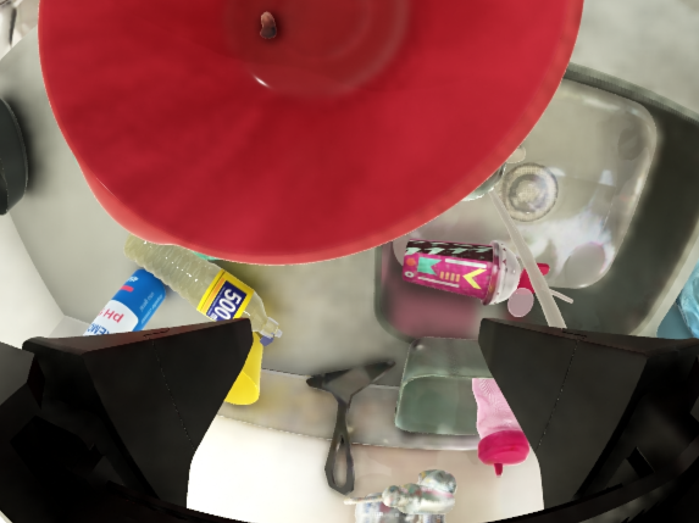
Would you mind estimating how wide the pink tumbler at (x=460, y=266) is in cm?
approx. 6.6 cm
I'd like the real length of the pink tumbler at (x=460, y=266), please. Answer in cm.
approx. 11.6 cm
